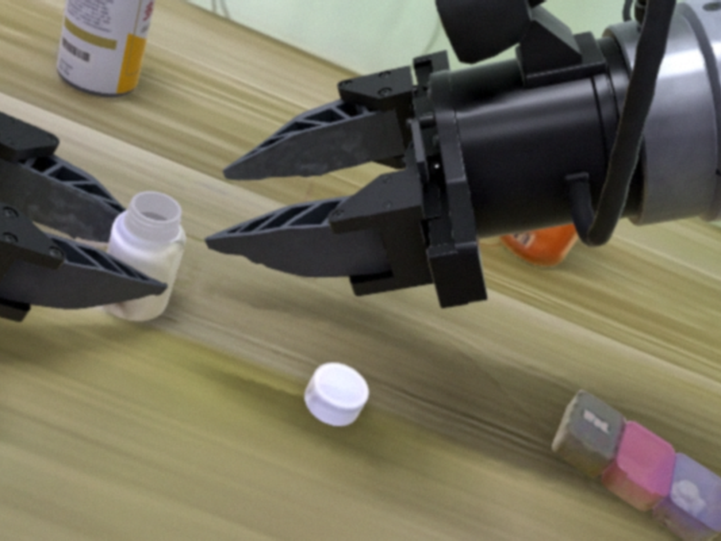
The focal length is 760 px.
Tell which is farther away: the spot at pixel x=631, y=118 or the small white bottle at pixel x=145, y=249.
the small white bottle at pixel x=145, y=249

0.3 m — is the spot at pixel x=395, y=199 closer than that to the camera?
yes

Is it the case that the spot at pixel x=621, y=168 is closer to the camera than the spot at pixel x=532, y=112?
yes

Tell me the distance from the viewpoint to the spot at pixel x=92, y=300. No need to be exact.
0.31 m

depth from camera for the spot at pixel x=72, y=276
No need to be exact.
0.30 m

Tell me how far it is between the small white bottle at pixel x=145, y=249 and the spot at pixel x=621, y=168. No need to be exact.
0.20 m

